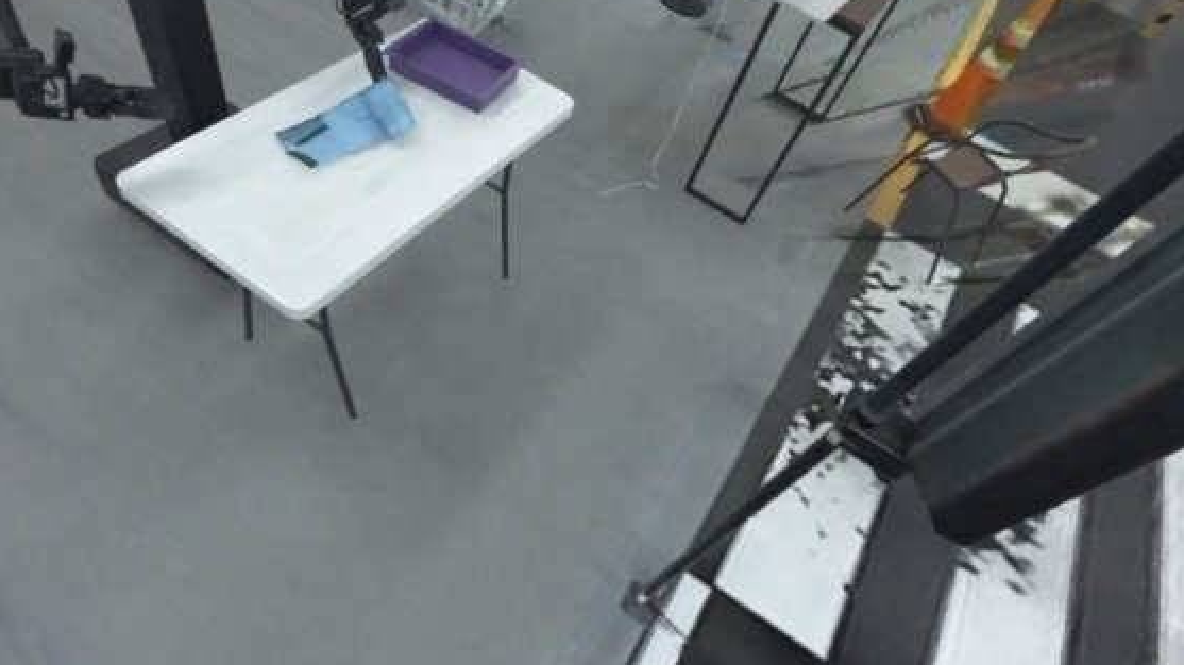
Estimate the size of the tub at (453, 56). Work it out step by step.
True size ≈ 34.5 cm
Edges: (402, 37), (505, 89)
Size in pixels = √((505 − 402)² + (89 − 37)²) = 115 px
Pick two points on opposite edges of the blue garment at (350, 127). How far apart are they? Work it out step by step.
True size ≈ 34.5 cm
Edges: (294, 157), (405, 99)
Size in pixels = √((405 − 294)² + (157 − 99)²) = 125 px
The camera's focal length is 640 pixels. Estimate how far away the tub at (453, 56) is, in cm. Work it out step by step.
Distance from the camera = focal length × true size / size in pixels = 640 × 34.5 / 115 = 192.0 cm
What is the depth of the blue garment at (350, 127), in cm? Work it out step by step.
Distance from the camera = focal length × true size / size in pixels = 640 × 34.5 / 125 = 176.6 cm
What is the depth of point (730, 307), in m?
2.784
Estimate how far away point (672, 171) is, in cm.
321.4
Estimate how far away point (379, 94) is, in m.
1.752
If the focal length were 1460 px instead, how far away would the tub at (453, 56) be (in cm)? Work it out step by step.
Distance from the camera = focal length × true size / size in pixels = 1460 × 34.5 / 115 = 438.0 cm
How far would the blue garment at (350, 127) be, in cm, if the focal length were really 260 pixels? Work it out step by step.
Distance from the camera = focal length × true size / size in pixels = 260 × 34.5 / 125 = 71.8 cm
